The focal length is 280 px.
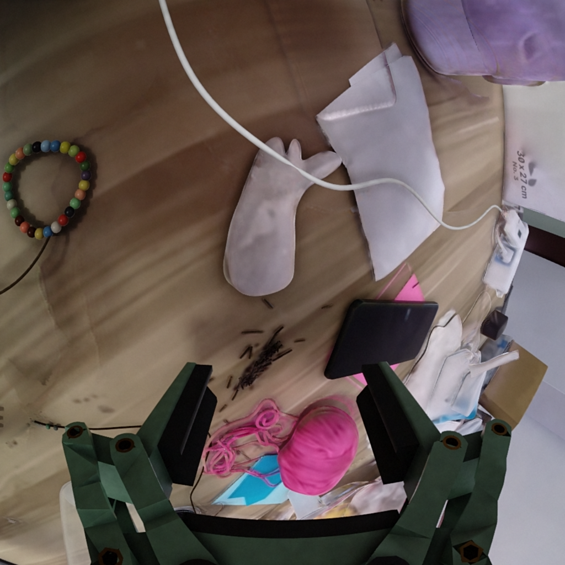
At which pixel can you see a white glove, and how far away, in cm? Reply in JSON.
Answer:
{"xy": [259, 261], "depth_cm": 14.7}

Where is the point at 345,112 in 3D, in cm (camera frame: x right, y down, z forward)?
(4.1, -11.1, 15.9)

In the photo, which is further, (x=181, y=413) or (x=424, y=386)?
(x=424, y=386)

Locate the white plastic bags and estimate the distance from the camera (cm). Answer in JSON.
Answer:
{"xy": [447, 388], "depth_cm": 34.2}

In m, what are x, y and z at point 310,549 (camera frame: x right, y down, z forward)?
(0.006, 0.057, 0.042)

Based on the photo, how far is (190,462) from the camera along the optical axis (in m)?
0.082

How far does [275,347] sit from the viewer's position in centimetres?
20.2

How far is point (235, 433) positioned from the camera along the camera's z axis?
0.214 meters

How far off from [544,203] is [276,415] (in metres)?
0.470

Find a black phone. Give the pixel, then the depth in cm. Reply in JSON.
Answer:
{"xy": [371, 334], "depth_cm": 25.3}

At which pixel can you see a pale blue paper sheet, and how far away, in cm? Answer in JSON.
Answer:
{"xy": [226, 501], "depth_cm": 26.3}

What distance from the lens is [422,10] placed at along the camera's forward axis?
0.126m

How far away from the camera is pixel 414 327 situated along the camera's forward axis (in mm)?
297

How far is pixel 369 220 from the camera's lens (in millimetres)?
203

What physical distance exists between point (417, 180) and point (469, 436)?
21.2 cm

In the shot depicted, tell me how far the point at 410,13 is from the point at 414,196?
16.4 centimetres

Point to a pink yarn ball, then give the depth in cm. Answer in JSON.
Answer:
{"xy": [325, 428], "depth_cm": 22.8}

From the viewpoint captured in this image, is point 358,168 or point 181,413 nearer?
point 181,413

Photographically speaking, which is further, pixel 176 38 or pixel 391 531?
pixel 176 38

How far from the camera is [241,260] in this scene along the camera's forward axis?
146mm

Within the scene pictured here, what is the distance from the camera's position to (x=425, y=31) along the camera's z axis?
0.140 metres

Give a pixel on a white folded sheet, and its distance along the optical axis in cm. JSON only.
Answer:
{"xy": [372, 122], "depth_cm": 17.2}

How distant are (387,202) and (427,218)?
69 millimetres
